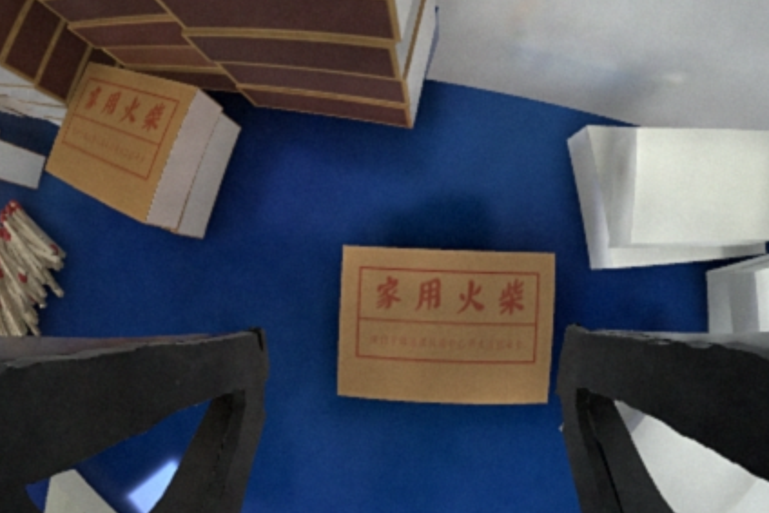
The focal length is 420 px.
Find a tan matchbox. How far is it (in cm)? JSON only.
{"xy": [447, 350], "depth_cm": 9.1}
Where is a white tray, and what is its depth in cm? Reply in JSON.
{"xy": [722, 164], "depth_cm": 8.3}
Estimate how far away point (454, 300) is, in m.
0.093
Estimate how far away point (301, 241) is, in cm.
11.2
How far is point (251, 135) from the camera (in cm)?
11.8
